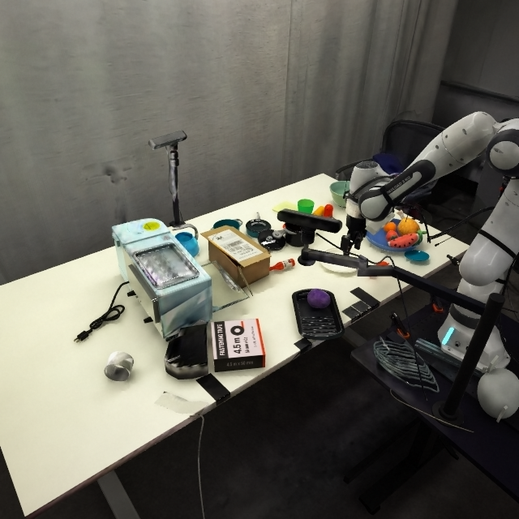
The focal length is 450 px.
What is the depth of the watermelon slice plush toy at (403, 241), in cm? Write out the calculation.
Physical size ≈ 12.6 cm
Endpoints: (389, 246), (419, 236)
Size in the image = √((419 − 389)² + (246 − 236)²) = 32 px
Distance from the camera = focal length × physical size / size in the image = 450 × 12.6 / 32 = 177.2 cm
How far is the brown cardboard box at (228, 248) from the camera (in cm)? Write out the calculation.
Physical size ≈ 29.5 cm
Endpoints: (206, 231), (265, 277)
Size in the image = √((265 − 206)² + (277 − 231)²) = 75 px
Distance from the camera = focal length × physical size / size in the image = 450 × 29.5 / 75 = 177.0 cm
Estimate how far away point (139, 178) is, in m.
2.101
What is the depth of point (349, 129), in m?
2.895
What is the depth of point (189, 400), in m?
1.279
